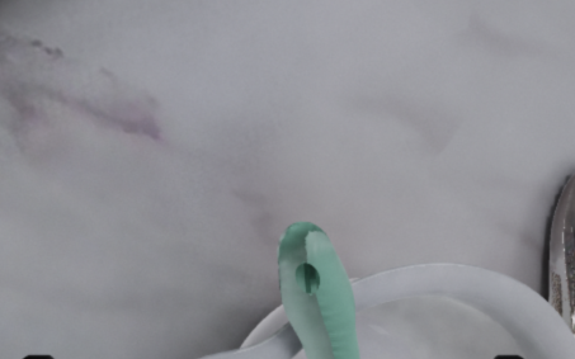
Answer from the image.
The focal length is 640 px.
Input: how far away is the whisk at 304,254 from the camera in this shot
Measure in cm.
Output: 18.3 cm
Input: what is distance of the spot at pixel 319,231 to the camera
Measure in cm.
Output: 18.6 cm
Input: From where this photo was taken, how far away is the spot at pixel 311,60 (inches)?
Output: 15.5 in
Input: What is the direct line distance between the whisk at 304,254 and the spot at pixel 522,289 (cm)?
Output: 16.6 cm
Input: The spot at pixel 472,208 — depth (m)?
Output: 0.445 m
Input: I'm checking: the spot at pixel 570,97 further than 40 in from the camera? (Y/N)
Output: N
